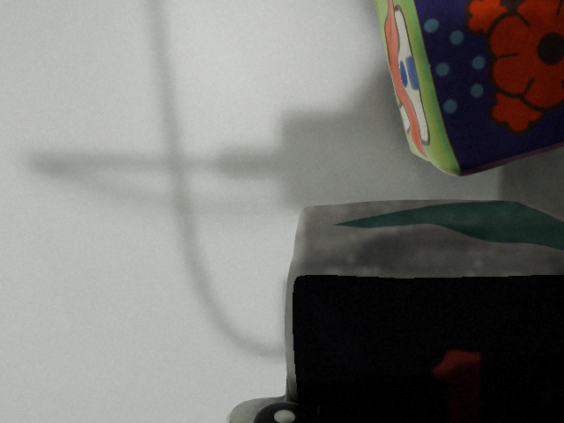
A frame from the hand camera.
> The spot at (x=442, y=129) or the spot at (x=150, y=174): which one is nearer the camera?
the spot at (x=442, y=129)
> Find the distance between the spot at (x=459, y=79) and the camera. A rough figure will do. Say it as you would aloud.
eight inches
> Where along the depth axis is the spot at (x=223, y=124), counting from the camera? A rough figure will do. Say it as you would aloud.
twelve inches
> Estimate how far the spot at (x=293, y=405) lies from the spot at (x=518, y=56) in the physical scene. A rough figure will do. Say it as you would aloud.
six inches
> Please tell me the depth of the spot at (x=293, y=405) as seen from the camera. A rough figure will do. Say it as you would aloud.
five inches
